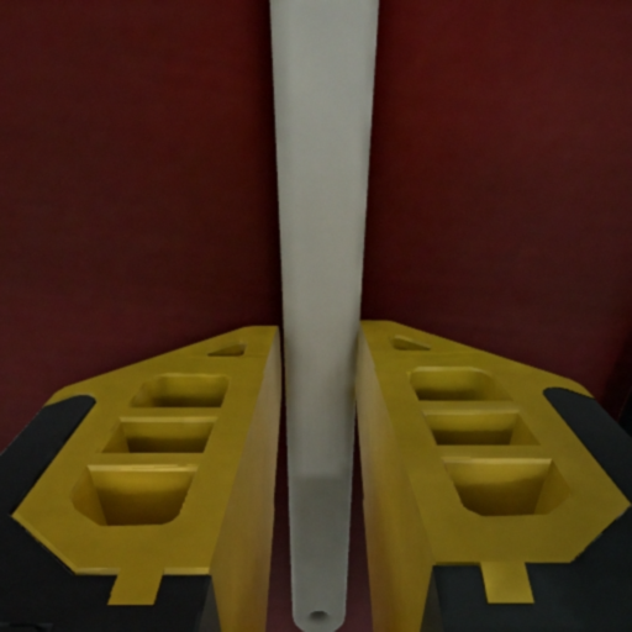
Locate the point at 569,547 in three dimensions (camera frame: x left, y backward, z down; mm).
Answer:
(-21, -61, 19)

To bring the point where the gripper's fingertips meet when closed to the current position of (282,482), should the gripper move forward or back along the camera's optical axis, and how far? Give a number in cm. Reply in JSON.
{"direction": "forward", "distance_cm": 4.1}

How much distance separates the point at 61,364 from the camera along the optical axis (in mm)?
140

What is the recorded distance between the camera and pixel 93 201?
4.65 inches

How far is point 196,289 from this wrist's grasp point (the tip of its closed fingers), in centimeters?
2.6

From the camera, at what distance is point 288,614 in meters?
0.198

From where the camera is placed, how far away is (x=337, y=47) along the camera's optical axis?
85 millimetres

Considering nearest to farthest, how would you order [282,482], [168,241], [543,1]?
[543,1] < [168,241] < [282,482]

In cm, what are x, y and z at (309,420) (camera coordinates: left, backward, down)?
(0.1, -12.5, 1.8)

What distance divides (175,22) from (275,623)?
0.523 ft

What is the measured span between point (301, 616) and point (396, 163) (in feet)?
0.346

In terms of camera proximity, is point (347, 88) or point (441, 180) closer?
point (347, 88)

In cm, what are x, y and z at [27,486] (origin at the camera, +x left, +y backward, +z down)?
(2.8, -7.1, 1.6)

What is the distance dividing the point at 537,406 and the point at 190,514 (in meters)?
0.042

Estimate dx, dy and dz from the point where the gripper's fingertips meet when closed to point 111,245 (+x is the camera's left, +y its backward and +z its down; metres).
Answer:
(0.035, -0.002, -0.018)

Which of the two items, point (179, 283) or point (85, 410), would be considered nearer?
point (85, 410)

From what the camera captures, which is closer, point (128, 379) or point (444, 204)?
point (128, 379)

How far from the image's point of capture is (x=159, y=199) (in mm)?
118

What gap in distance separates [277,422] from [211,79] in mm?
53

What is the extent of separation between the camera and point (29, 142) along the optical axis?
0.366 ft

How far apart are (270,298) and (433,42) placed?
0.051 m

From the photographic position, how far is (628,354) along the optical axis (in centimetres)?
13.9

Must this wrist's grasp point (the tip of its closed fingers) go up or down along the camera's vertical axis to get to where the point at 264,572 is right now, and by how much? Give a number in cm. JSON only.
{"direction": "down", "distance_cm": 2.9}

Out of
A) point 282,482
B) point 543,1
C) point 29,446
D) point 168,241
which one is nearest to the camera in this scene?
point 29,446

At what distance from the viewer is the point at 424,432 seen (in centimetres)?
8.0

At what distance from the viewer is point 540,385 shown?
0.300ft
